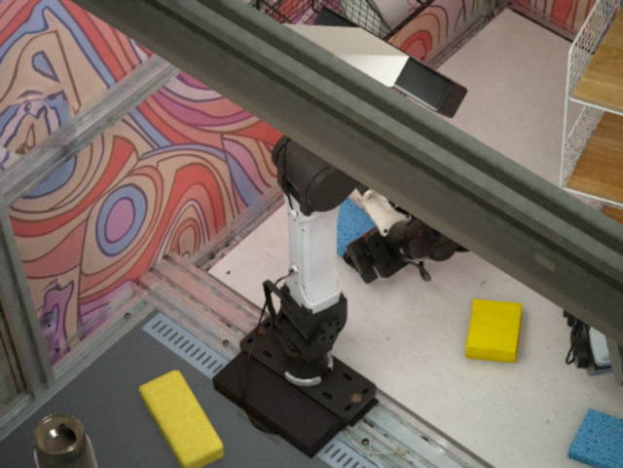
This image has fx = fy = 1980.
[request] What's the camera's distance to pixel (529, 71) (feet)?
[reply] I'd estimate 10.0 feet.
[request] What's the camera's distance to the white wire shelf at (597, 151) (feet)?
[reply] I'd estimate 8.6 feet.
[request] What's the camera's distance to pixel (148, 265) (feet)?
[reply] I'd estimate 9.3 feet.
[request] What's the camera's distance to pixel (134, 195) (feet)?
[reply] I'd estimate 9.0 feet.
[request] What's the camera's distance to the yellow cleaning sponge at (492, 329) (feet)?
[reply] I'd estimate 8.9 feet.
[request] What's the camera's distance to pixel (195, 91) (feet)?
[reply] I'd estimate 8.9 feet.
[request] Estimate the camera's range to pixel (497, 243). Answer in feet.
[reply] Depth: 5.3 feet.
[request] Judging from the image, how far is the white wire shelf at (597, 151) from the yellow cleaning sponge at (492, 329) (feet)?
[reply] Around 0.9 feet.
